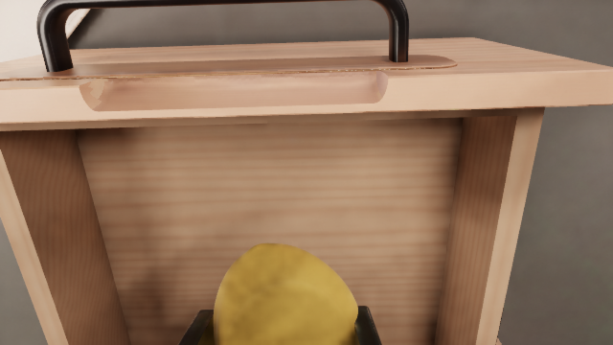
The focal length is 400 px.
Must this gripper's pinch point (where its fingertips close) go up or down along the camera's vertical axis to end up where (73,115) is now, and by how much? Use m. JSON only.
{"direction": "up", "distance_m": 0.085}

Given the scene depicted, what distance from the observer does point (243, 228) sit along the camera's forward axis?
0.298 metres

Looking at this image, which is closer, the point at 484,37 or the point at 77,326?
the point at 77,326

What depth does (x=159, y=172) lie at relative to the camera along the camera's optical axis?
0.280 metres

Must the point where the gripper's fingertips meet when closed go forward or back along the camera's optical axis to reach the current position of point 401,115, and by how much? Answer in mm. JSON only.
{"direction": "forward", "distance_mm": 43}

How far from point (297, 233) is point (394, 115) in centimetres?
13.6

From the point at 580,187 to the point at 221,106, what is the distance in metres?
0.341

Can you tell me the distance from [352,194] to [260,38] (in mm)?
135

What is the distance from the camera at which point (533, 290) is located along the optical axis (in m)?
0.404

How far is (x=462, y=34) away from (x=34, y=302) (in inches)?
13.35

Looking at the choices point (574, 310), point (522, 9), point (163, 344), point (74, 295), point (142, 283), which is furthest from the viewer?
point (574, 310)

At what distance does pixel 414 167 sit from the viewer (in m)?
0.280

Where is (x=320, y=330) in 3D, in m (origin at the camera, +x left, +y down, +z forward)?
(-0.005, 0.051, 0.130)

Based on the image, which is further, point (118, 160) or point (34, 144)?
point (118, 160)

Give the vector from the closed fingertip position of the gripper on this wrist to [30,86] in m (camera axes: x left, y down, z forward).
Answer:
(0.102, -0.096, 0.003)

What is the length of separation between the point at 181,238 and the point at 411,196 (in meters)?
0.174

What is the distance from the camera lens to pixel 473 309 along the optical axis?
10.18 inches

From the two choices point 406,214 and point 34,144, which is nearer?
point 34,144

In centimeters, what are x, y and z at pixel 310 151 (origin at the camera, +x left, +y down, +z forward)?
(-0.3, -1.4, 27.5)

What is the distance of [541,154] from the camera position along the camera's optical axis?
34.1 cm

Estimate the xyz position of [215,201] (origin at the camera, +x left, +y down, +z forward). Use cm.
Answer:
(6.6, 2.1, 28.9)

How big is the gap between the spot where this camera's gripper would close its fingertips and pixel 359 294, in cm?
18.0

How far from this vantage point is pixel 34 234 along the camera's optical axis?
0.226 meters

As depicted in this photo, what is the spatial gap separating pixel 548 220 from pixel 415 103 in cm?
28.5

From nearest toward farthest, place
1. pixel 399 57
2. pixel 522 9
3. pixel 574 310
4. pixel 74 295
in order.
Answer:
pixel 399 57 < pixel 74 295 < pixel 522 9 < pixel 574 310

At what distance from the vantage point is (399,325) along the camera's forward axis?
33.6 cm

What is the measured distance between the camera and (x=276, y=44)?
285 mm
